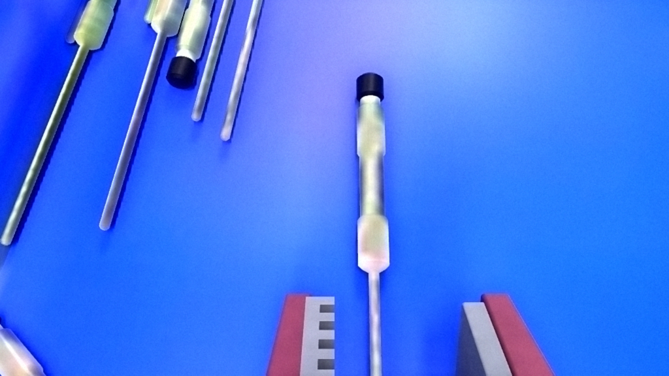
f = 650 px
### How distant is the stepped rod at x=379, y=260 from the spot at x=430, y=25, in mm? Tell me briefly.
~59mm

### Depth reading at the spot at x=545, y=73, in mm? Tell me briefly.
Its depth is about 144mm.

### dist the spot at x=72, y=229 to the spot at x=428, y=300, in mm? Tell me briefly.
About 72mm.

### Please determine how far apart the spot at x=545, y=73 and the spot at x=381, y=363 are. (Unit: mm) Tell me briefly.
They're about 73mm apart.

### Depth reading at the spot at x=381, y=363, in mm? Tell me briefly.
It's roughly 120mm from the lens.

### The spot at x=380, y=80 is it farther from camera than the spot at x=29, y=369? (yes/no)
yes

